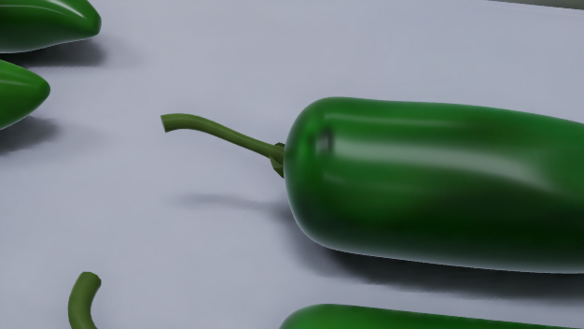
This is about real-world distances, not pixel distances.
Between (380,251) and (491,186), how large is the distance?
0.110ft

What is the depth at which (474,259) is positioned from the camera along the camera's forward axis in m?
0.155

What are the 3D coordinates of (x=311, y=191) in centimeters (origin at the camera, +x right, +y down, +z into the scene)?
(0.5, 0.7, 15.5)

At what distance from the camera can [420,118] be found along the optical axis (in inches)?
6.18

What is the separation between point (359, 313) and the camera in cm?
12.5

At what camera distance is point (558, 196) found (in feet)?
0.474

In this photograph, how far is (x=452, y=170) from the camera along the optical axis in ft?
0.488

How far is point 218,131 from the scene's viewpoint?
17.4 cm

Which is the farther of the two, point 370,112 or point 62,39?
point 62,39

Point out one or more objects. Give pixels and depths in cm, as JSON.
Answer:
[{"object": "green pepper", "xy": [423, 164], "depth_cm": 15.0}]

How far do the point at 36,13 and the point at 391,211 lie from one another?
0.174 metres

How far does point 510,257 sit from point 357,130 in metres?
0.049

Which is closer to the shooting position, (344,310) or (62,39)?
(344,310)

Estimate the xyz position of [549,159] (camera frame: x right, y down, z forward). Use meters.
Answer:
(0.062, -0.001, 0.148)

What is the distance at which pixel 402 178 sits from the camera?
0.150 meters

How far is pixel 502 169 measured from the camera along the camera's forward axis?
0.484 feet
